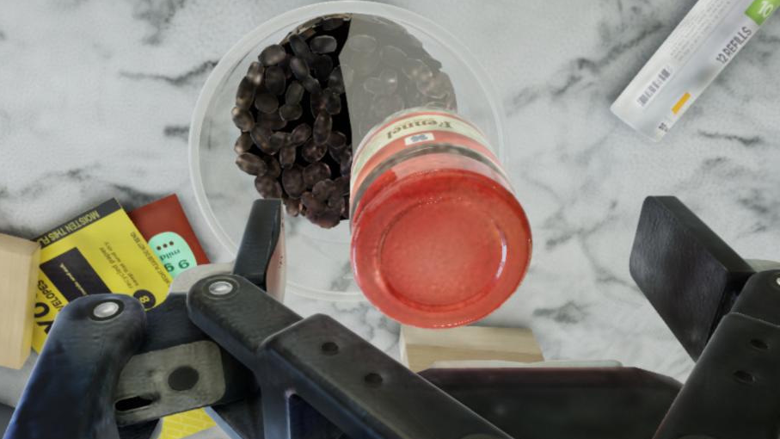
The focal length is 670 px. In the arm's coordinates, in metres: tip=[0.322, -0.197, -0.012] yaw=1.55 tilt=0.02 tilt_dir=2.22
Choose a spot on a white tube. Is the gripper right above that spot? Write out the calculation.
White tube: at (686, 53)
Going straight down, the gripper lands at: (432, 160)
Gap right in the image ≈ 0.123 m
Gap up in the image ≈ 0.009 m
Image right, in the arm's axes = (cos(yaw), sin(yaw)) = (cos(1.55), sin(1.55)) = (0.021, 1.000)
Image up, in the arm's axes = (-sin(yaw), cos(yaw)) = (-1.000, 0.021)
Move = gap right * image right + gap up * image up = 0.123 * (0.021, 1.000) + 0.009 * (-1.000, 0.021) = (-0.006, 0.123) m
Target = tip + move = (0.322, -0.197) + (-0.006, 0.123) = (0.316, -0.074) m
Length of the move = sqrt((-0.006)^2 + 0.123^2) = 0.123 m
Lined up (within 0.02 m)? 0.123 >= 0.02, so no
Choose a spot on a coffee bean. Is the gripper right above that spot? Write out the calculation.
Coffee bean: at (292, 179)
Going straight down, the gripper lands at: (432, 160)
Gap right in the image ≈ -0.045 m
Gap up in the image ≈ -0.020 m
Image right, in the arm's axes = (cos(yaw), sin(yaw)) = (cos(1.55), sin(1.55)) = (0.021, 1.000)
Image up, in the arm's axes = (-sin(yaw), cos(yaw)) = (-1.000, 0.021)
Move = gap right * image right + gap up * image up = -0.045 * (0.021, 1.000) + (-0.020) * (-1.000, 0.021) = (0.019, -0.045) m
Target = tip + move = (0.322, -0.197) + (0.019, -0.045) = (0.341, -0.242) m
Length of the move = sqrt(0.019^2 + (-0.045)^2) = 0.049 m
Lined up (within 0.02 m)? 0.049 >= 0.02, so no
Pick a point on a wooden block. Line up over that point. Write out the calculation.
Wooden block: at (8, 312)
Going straight down, the gripper lands at: (432, 160)
Gap right in the image ≈ -0.204 m
Gap up in the image ≈ -0.122 m
Image right, in the arm's axes = (cos(yaw), sin(yaw)) = (cos(1.55), sin(1.55)) = (0.021, 1.000)
Image up, in the arm's axes = (-sin(yaw), cos(yaw)) = (-1.000, 0.021)
Move = gap right * image right + gap up * image up = -0.204 * (0.021, 1.000) + (-0.122) * (-1.000, 0.021) = (0.118, -0.207) m
Target = tip + move = (0.322, -0.197) + (0.118, -0.207) = (0.440, -0.404) m
Length of the move = sqrt(0.118^2 + (-0.207)^2) = 0.238 m
Lined up already (within 0.02 m)? 0.238 >= 0.02, so no
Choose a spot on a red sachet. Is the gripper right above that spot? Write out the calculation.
Red sachet: at (160, 228)
Going straight down, the gripper lands at: (432, 160)
Gap right in the image ≈ -0.119 m
Gap up in the image ≈ -0.080 m
Image right, in the arm's axes = (cos(yaw), sin(yaw)) = (cos(1.55), sin(1.55)) = (0.021, 1.000)
Image up, in the arm's axes = (-sin(yaw), cos(yaw)) = (-1.000, 0.021)
Move = gap right * image right + gap up * image up = -0.119 * (0.021, 1.000) + (-0.080) * (-1.000, 0.021) = (0.078, -0.121) m
Target = tip + move = (0.322, -0.197) + (0.078, -0.121) = (0.400, -0.318) m
Length of the move = sqrt(0.078^2 + (-0.121)^2) = 0.144 m
Lined up (within 0.02 m)? 0.144 >= 0.02, so no
